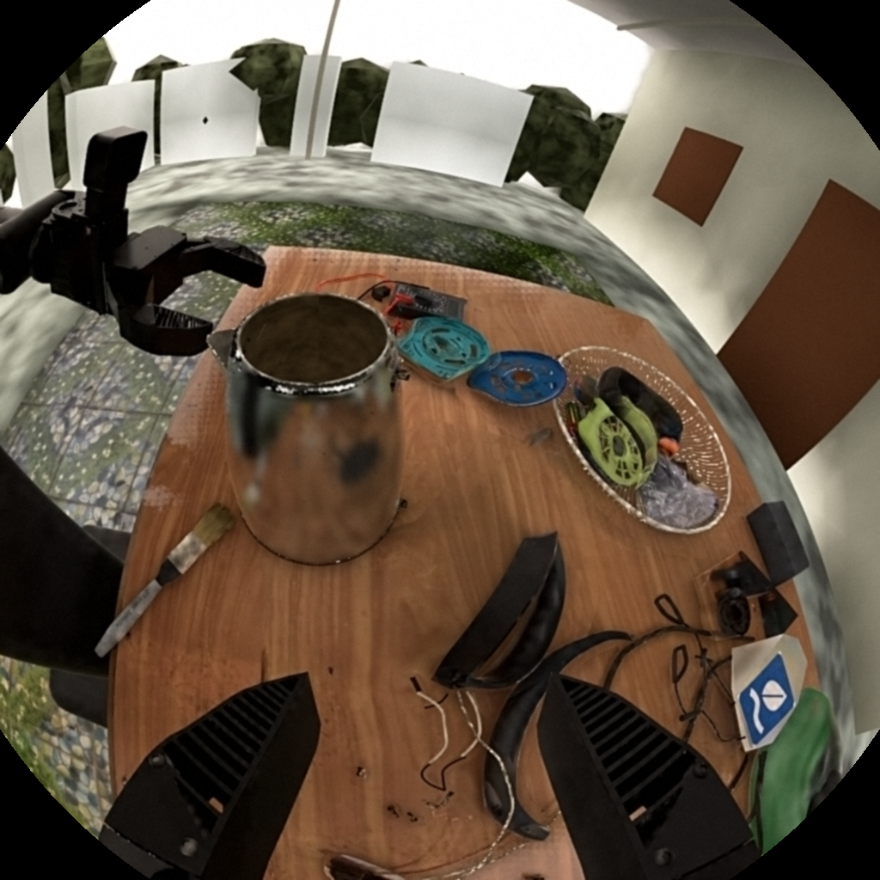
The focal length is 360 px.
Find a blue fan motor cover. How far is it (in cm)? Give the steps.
Position in the image: (528, 379)
Edge pixels: (467, 378), (566, 378)
Apparent span = 566 − 467 = 99 px
True span ≈ 13.3 cm
Distance = focal length × true span ÷ apparent span = 360 × 13.3 ÷ 99 = 48.4 cm
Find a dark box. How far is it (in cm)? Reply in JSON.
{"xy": [784, 563], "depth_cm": 36.6}
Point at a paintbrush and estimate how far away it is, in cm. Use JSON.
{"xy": [178, 556], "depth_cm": 24.3}
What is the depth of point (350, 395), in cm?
18.3
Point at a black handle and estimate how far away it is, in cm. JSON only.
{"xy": [530, 565], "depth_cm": 31.4}
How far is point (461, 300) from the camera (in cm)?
57.4
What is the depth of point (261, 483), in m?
0.210
